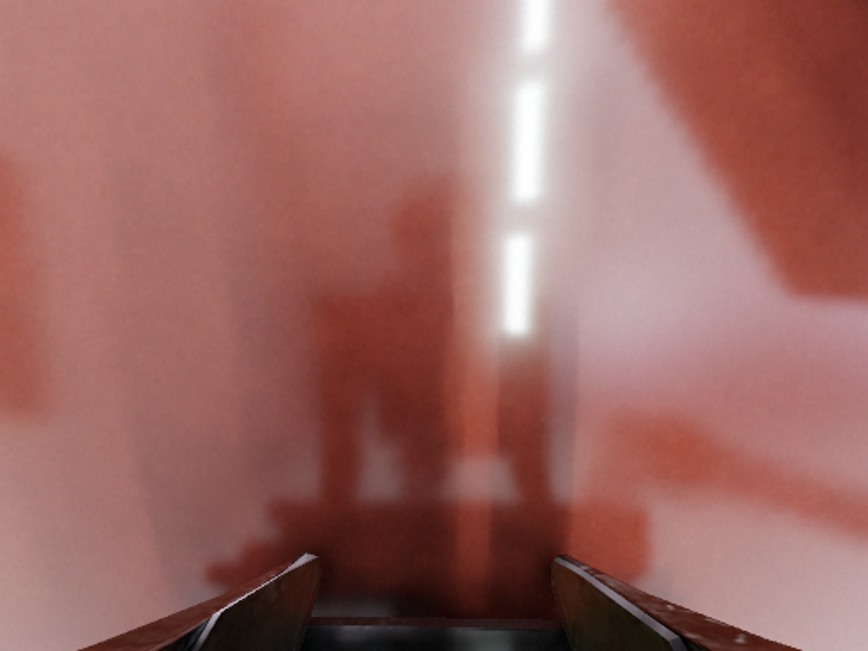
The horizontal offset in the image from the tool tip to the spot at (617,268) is 2.1 inches to the right.
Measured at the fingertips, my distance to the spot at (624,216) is 4.7 inches.
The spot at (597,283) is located 4.0 inches from the end effector's fingertips.
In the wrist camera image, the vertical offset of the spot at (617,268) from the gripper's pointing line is 3.6 inches up.
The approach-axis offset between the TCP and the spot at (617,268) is 0.5 inches.
